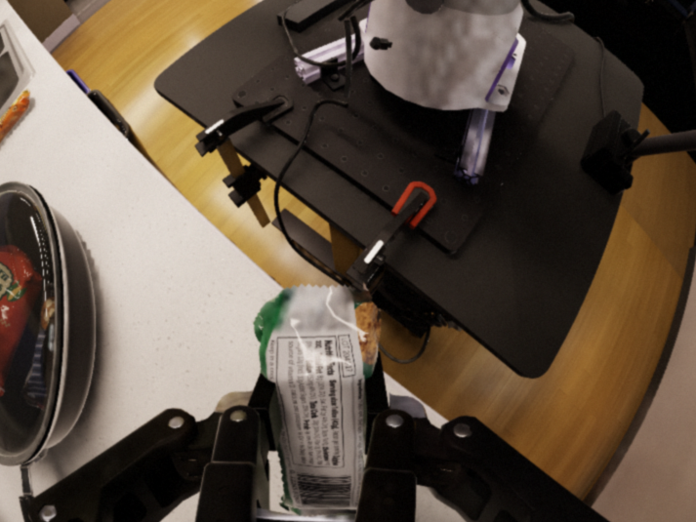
[INFO] farther object (the spot at pixel column 183, row 320 | the spot at pixel column 130, row 443): The spot at pixel column 183, row 320
[INFO] far object the frying pan at column 66, row 240 vs the spot at pixel column 515, row 416: The spot at pixel column 515, row 416
[INFO] Euclidean distance the frying pan at column 66, row 240 to the spot at pixel column 583, row 60: 74.7 centimeters
[INFO] the spot at pixel column 679, row 141 depth value: 19.8 centimeters
